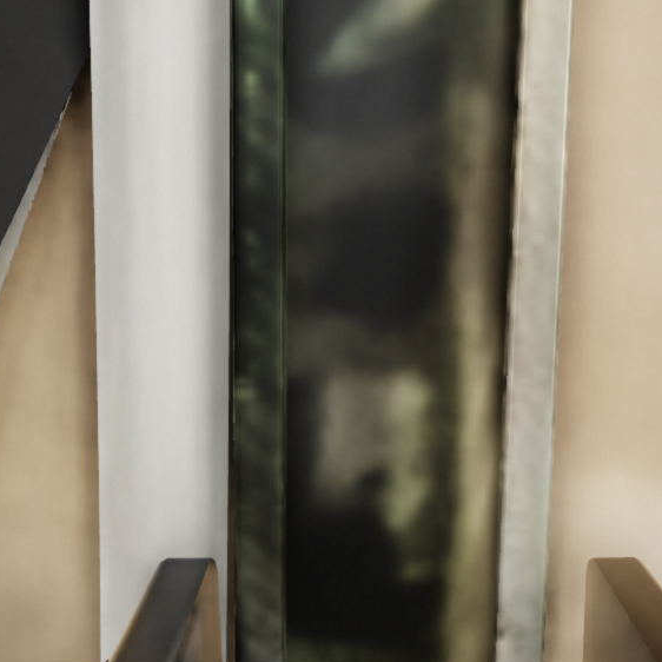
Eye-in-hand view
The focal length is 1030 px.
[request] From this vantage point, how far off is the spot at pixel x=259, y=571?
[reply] 12.8 centimeters
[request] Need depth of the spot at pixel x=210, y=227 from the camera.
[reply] 13.0 centimeters
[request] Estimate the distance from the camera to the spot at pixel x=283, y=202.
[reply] 12.2 centimeters
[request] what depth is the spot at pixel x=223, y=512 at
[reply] 13.7 centimeters
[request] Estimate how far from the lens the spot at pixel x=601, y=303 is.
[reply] 13.9 centimeters
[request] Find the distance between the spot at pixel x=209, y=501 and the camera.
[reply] 13.5 centimeters
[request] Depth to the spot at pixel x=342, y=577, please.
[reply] 13.0 centimeters
